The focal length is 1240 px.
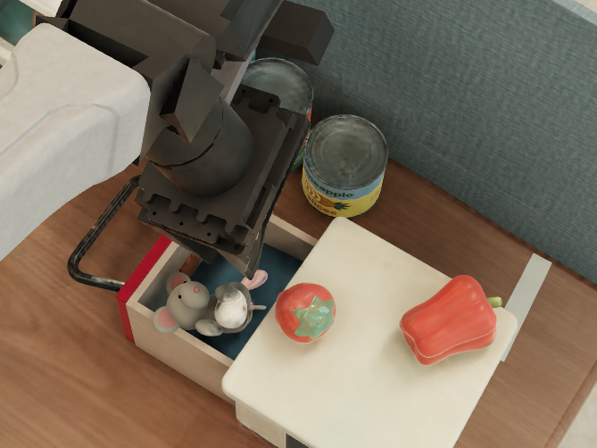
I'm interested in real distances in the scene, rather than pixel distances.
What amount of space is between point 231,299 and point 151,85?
11.09 inches

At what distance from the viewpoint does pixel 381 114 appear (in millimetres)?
958

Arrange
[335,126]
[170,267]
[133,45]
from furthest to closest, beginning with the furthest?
[335,126] → [170,267] → [133,45]

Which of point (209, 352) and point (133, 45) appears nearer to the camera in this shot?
point (133, 45)

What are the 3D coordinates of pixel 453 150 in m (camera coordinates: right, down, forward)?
(0.117, -0.055, 0.935)

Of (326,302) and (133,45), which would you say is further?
(326,302)

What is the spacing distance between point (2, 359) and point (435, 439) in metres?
0.33

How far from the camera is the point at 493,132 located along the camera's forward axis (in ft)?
2.90

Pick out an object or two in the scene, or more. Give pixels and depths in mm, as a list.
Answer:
- red bell pepper (454,303): 793 mm
- red strawberry (314,307): 793 mm
- grey plush mouse (204,308): 842 mm

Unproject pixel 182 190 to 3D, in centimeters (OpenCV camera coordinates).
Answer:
(-7.1, -2.0, 75.7)

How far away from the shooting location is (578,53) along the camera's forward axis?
2.480ft

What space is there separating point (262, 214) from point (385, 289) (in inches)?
4.83

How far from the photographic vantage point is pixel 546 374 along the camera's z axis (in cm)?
92.7

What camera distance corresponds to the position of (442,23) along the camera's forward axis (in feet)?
2.68

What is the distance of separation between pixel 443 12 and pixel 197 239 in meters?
0.22

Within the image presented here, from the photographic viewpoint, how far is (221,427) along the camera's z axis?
2.954 feet

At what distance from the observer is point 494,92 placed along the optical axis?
842mm

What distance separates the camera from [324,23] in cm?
74.1
